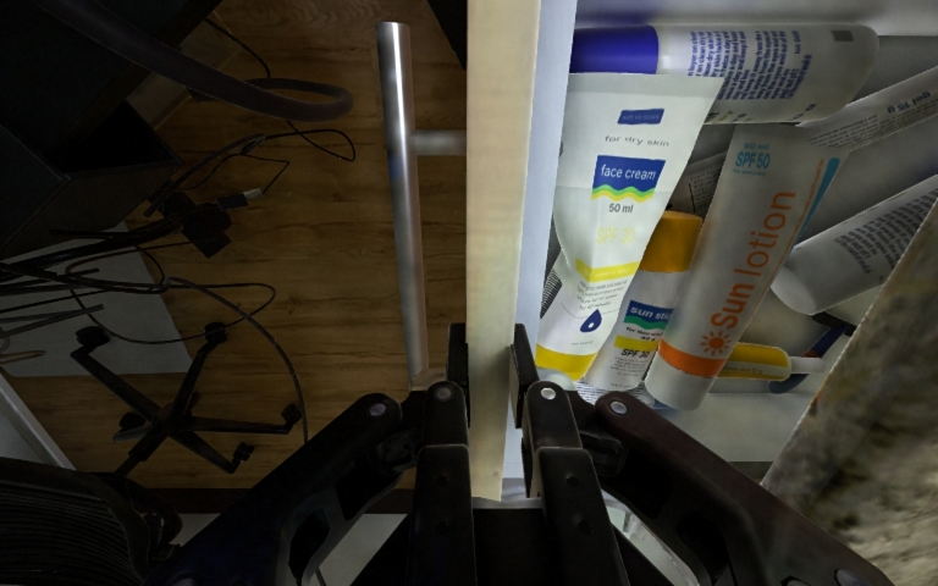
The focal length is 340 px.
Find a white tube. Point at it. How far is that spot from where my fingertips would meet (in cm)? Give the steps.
Where the fingertips would meet: pixel (487, 340), depth ≈ 14.5 cm
White tube: pixel (726, 299), depth ≈ 18.0 cm
Forward = object depth − fingertip depth = 18.0 − 14.5 = 3.5 cm
Right of the fingertips ≈ 12.8 cm
Down from the fingertips ≈ -1.7 cm
Straight-line distance = √(forward² + right² + down²) = √(3.5² + 12.8² + (-1.7)²) = 13.4 cm
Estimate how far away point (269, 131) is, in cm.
80.7
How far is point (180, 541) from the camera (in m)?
1.242
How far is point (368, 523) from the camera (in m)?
1.302
